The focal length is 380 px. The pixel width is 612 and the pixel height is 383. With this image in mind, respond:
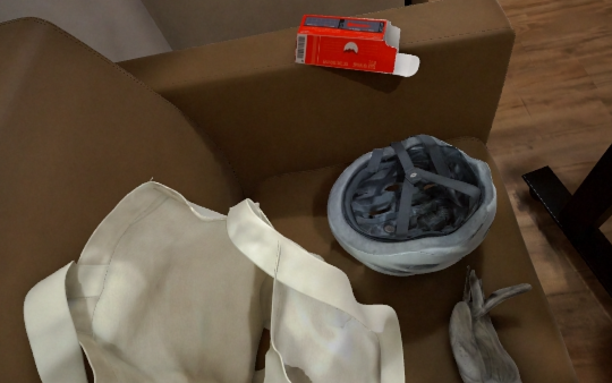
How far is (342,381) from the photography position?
0.39m

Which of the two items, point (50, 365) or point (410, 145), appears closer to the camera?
point (50, 365)

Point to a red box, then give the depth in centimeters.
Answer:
(317, 48), 55.5 centimeters

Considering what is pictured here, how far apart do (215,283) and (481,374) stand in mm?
380

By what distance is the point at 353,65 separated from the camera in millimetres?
550

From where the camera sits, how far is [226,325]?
56.2cm

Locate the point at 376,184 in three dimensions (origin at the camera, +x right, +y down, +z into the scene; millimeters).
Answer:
(119, -13, 622)

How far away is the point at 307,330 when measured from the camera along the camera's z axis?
348 millimetres

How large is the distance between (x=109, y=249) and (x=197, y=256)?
0.12 meters

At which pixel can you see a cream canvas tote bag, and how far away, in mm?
[179, 281], 488 mm

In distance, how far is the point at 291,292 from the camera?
0.33 metres

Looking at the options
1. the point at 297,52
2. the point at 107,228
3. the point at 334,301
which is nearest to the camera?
the point at 334,301

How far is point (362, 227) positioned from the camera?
1.933 ft

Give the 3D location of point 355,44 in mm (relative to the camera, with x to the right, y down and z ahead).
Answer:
(72, -210, 534)

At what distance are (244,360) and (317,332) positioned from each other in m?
0.29

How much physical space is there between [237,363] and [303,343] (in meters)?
0.29

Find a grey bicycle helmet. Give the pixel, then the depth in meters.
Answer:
(449,219), 0.592 meters

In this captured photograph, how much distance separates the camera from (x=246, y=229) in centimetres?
30.5

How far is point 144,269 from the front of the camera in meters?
0.43

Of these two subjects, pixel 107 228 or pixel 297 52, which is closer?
pixel 107 228
